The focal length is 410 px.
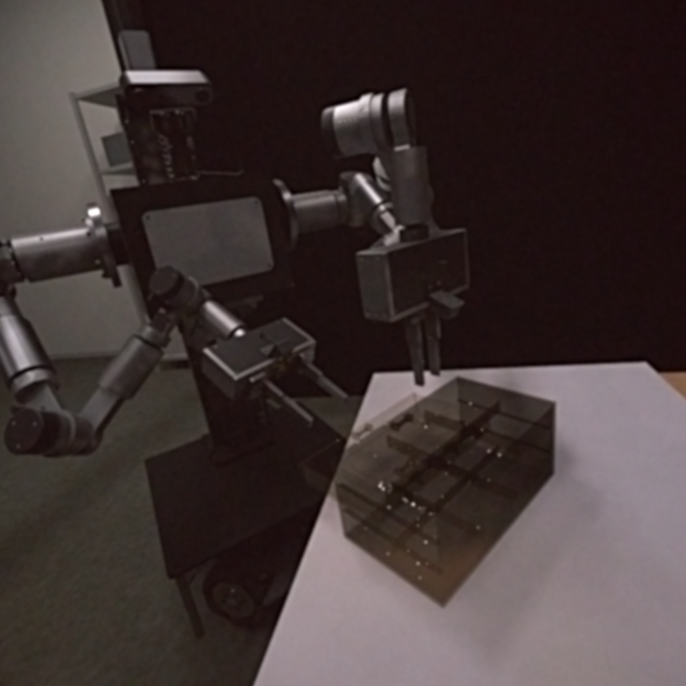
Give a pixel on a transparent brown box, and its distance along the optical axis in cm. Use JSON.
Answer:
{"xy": [500, 450], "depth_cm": 40.5}

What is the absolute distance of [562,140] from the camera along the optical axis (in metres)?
1.234

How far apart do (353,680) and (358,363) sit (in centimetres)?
144.4

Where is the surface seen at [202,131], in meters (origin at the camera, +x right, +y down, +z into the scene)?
(-0.519, -0.779, 1.497)

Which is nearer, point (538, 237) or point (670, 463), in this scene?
point (670, 463)

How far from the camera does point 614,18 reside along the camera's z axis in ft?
3.576

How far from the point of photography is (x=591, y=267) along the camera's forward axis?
1.341 metres

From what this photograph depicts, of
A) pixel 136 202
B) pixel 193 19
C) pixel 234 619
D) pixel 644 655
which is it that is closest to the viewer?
pixel 644 655

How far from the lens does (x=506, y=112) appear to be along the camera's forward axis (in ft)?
4.116

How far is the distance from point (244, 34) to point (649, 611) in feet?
5.511

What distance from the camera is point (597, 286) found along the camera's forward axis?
1.359 m

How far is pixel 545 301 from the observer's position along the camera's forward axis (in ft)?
4.751

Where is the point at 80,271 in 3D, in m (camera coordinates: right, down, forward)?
(-0.468, -0.127, 0.729)

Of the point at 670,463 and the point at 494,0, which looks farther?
the point at 494,0

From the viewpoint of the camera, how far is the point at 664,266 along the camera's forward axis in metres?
1.299

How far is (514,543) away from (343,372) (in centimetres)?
138.2

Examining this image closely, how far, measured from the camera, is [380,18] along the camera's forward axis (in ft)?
4.050

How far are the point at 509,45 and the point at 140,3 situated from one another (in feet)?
3.971
